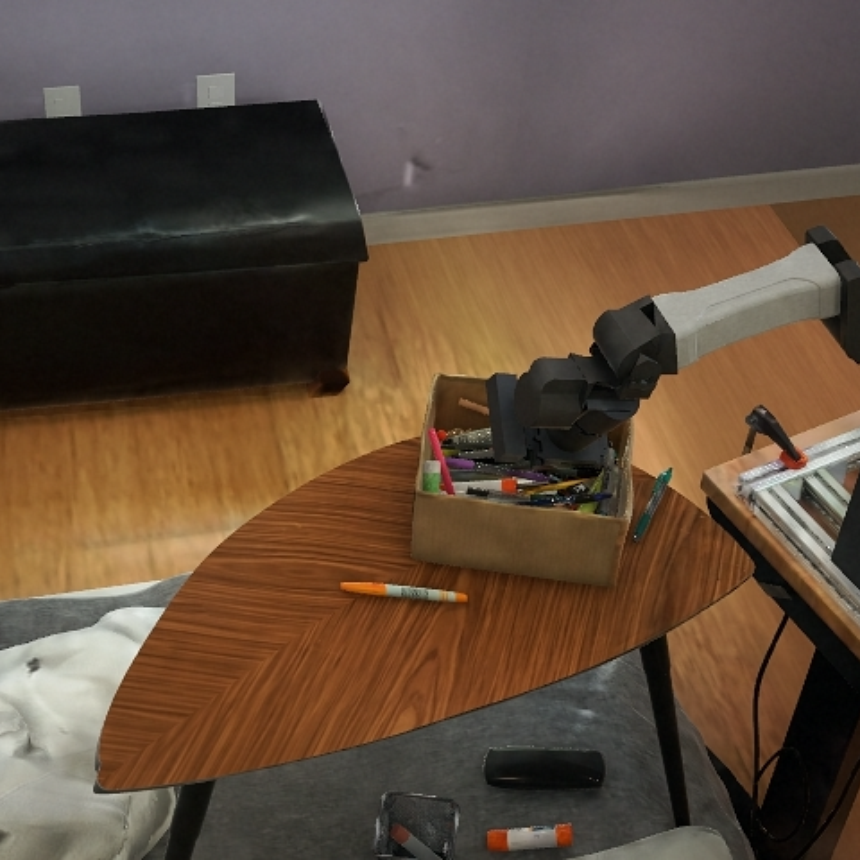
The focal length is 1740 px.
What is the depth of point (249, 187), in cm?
330.5
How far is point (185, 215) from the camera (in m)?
3.228
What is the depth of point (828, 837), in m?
2.467
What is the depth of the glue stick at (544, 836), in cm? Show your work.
Actual size ≈ 8.1 cm
Edge pixels: (507, 839), (571, 834)
Apparent size = √((571 − 507)² + (839 − 834)²) = 64 px
Distance from the camera = focal length × actual size / apparent size = 1740 × 8.1 / 64 = 220.2 cm
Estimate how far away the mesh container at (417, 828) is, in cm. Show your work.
Actual size ≈ 10.1 cm
Edge pixels: (376, 823), (456, 834)
Apparent size = √((456 − 376)² + (834 − 823)²) = 81 px
Distance from the camera = focal length × actual size / apparent size = 1740 × 10.1 / 81 = 217.0 cm
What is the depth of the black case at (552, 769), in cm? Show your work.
Actual size ≈ 15.9 cm
Edge pixels: (484, 769), (606, 769)
Apparent size = 606 − 484 = 122 px
Distance from the camera = focal length × actual size / apparent size = 1740 × 15.9 / 122 = 226.8 cm
